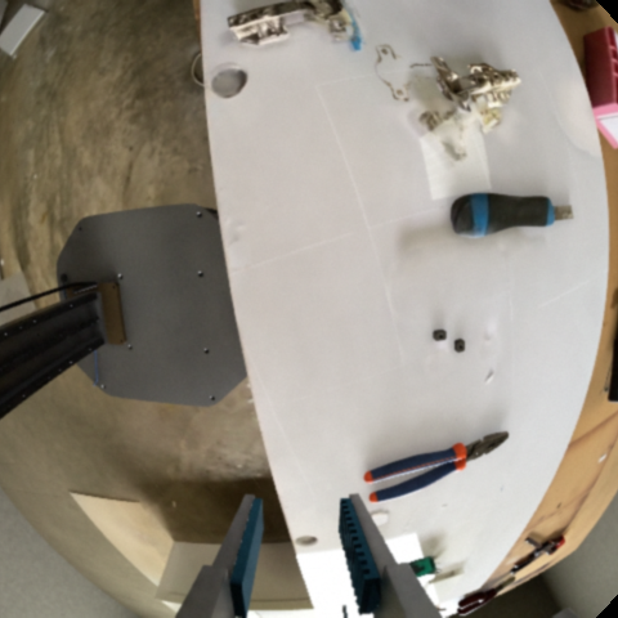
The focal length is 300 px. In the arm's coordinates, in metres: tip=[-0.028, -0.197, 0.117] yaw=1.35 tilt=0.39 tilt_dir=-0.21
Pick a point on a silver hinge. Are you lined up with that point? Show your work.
Silver hinge: pixel (458, 86)
Spot straight below the gripper: (298, 343)
Gap right in the picture ~ 0.153 m
Gap up in the picture ~ 0.258 m
Picture right, in the arm's axes = (cos(yaw), sin(yaw)) = (cos(1.35), sin(1.35)) = (0.219, 0.976)
Picture up, in the arm's axes = (-sin(yaw), cos(yaw)) = (-0.976, 0.219)
Move = gap right * picture right + gap up * picture up = 0.153 * (0.219, 0.976) + 0.258 * (-0.976, 0.219) = (-0.218, 0.206) m
Target = tip + move = (-0.028, -0.197) + (-0.218, 0.206) = (-0.246, 0.009) m
Length of the move = sqrt((-0.218)**2 + 0.206**2) = 0.300 m
Lined up (within 0.02 m)? 0.300 >= 0.02, so no
